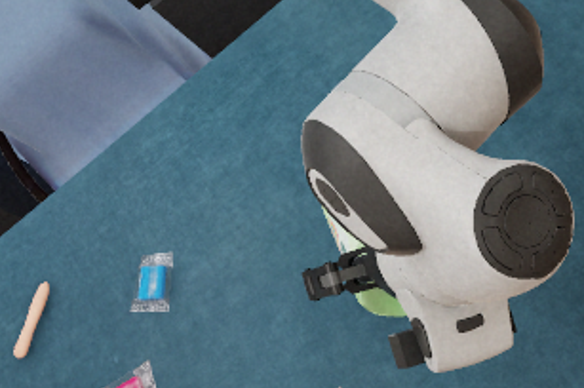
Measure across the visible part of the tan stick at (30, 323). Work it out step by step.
Actual span ≈ 9.1 cm
Edges: (18, 357), (46, 281)
Span in the image = sqrt((46 - 18)^2 + (357 - 281)^2) = 81 px
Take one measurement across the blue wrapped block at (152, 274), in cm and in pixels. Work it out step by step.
Actual span ≈ 6.4 cm
Edges: (149, 311), (154, 254)
Span in the image = sqrt((154 - 149)^2 + (311 - 254)^2) = 57 px
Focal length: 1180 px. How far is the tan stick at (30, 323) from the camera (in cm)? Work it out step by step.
Depth = focal length * actual span / span in the image = 1180 * 9.1 / 81 = 132.6 cm
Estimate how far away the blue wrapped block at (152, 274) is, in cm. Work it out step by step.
Depth = focal length * actual span / span in the image = 1180 * 6.4 / 57 = 132.5 cm
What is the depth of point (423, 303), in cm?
82.6
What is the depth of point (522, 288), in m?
0.718
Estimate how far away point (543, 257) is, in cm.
70.8
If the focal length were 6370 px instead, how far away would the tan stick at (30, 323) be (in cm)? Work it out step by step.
Depth = focal length * actual span / span in the image = 6370 * 9.1 / 81 = 715.6 cm
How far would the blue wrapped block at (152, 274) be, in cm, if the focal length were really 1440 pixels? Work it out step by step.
Depth = focal length * actual span / span in the image = 1440 * 6.4 / 57 = 161.7 cm
